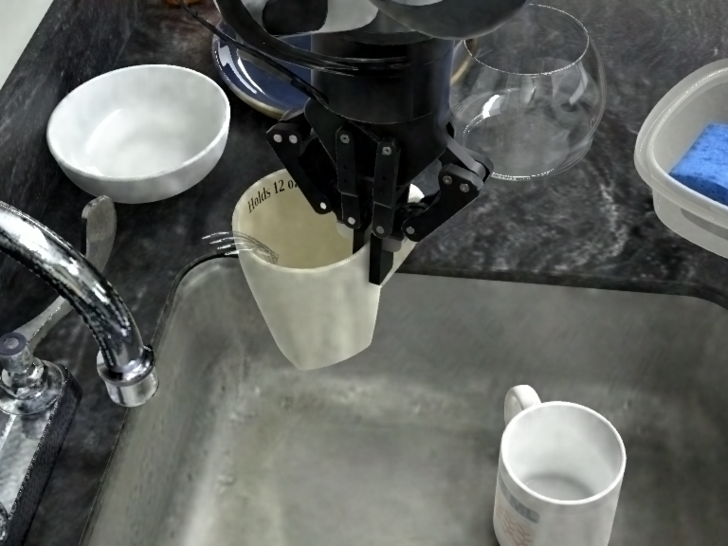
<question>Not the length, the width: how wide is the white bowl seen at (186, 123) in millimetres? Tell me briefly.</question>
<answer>137 mm wide.</answer>
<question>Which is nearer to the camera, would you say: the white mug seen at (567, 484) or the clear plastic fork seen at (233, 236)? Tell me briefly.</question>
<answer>The clear plastic fork.</answer>
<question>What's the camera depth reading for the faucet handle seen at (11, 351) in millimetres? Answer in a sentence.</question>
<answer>I'd estimate 656 mm.</answer>
